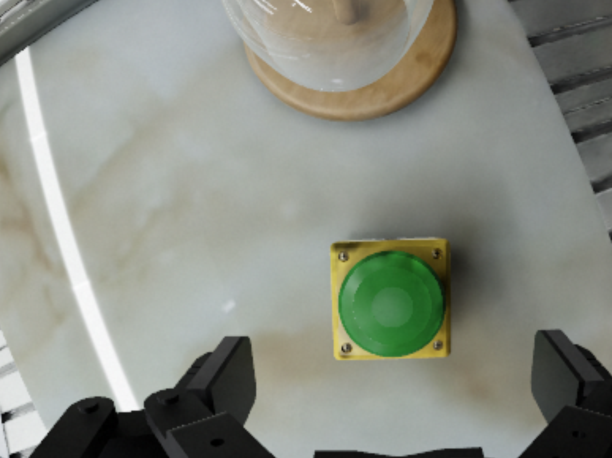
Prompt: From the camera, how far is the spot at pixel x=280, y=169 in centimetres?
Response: 36.4 cm

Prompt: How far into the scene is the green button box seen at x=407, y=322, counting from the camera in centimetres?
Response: 26.3 cm

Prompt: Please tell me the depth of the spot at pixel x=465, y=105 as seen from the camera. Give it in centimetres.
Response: 34.3 cm

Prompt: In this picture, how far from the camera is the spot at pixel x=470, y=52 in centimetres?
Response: 34.2 cm

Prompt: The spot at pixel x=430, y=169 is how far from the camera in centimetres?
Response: 34.7 cm

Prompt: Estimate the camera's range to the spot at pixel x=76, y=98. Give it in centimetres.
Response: 39.0 cm

